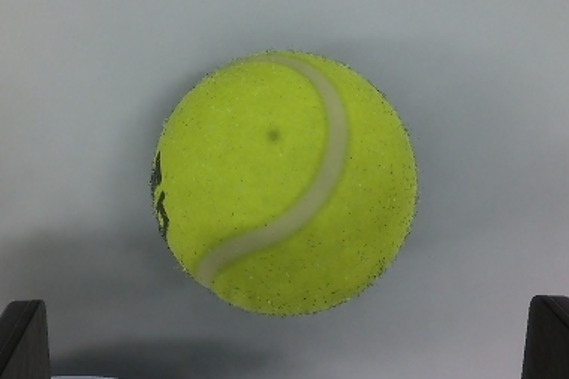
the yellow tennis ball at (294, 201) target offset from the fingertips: Right by 0.3 cm / up by 1.8 cm / forward by 1.4 cm.
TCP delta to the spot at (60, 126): Left by 6.1 cm / up by 1.9 cm / forward by 8.0 cm.
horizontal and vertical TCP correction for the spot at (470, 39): Right by 6.1 cm / up by 4.5 cm.
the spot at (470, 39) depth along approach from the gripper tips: 8.0 cm.
